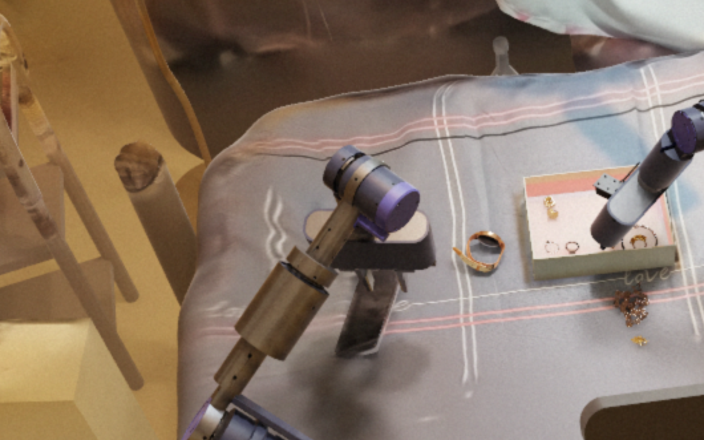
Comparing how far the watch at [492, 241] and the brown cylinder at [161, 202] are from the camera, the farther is the brown cylinder.
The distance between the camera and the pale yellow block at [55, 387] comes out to 213 centimetres.
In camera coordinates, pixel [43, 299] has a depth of 283 centimetres.
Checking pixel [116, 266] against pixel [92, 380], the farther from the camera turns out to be pixel [116, 266].
